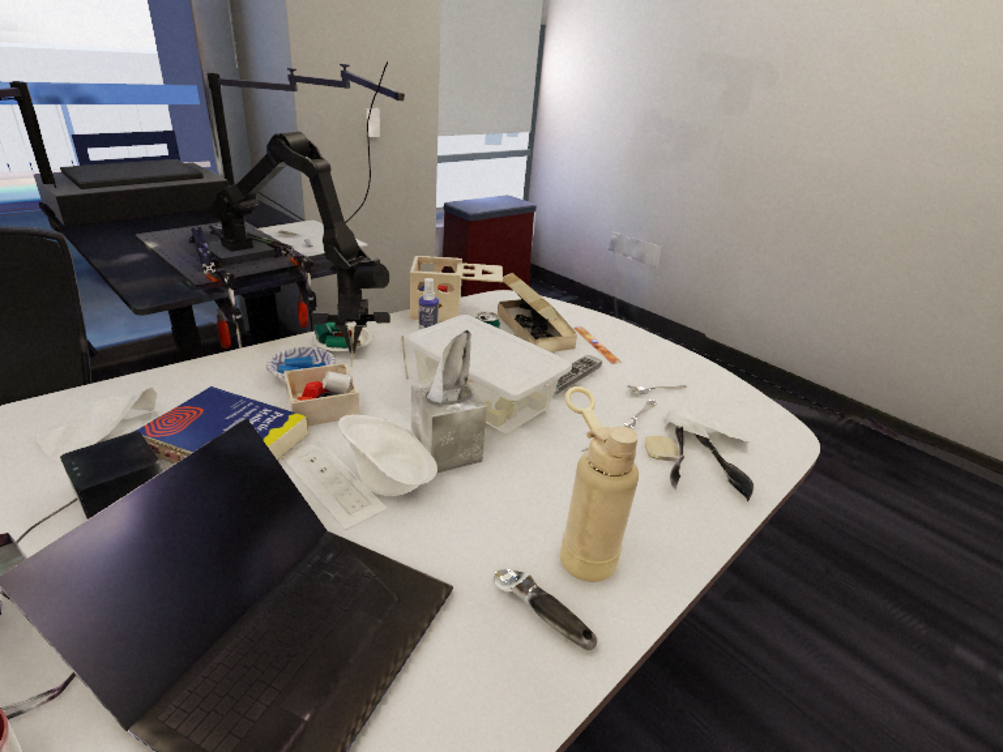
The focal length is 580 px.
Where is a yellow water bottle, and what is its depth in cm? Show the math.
Location: (605, 495)
Edge pixels: (573, 483), (637, 486)
Apparent size = √((637 - 573)² + (486 - 483)²) = 64 px
True size ≈ 9.0 cm
Distance from the camera = focal length × true size / apparent size = 580 × 9.0 / 64 = 81.6 cm
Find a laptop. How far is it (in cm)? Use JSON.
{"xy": [286, 611], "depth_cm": 78.6}
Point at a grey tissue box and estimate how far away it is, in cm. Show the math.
Location: (451, 436)
Edge pixels: (411, 410), (479, 396)
Apparent size = √((479 - 411)² + (410 - 396)²) = 69 px
True size ≈ 13.4 cm
Distance from the camera = focal length × true size / apparent size = 580 × 13.4 / 69 = 112.6 cm
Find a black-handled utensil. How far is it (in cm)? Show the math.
Location: (560, 623)
Edge pixels: (500, 570), (596, 642)
Apparent size = √((596 - 500)² + (642 - 570)²) = 120 px
True size ≈ 17.8 cm
Distance from the camera = focal length × true size / apparent size = 580 × 17.8 / 120 = 86.0 cm
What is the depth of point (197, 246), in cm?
151.0
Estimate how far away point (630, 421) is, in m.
1.270
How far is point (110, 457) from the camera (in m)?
0.947
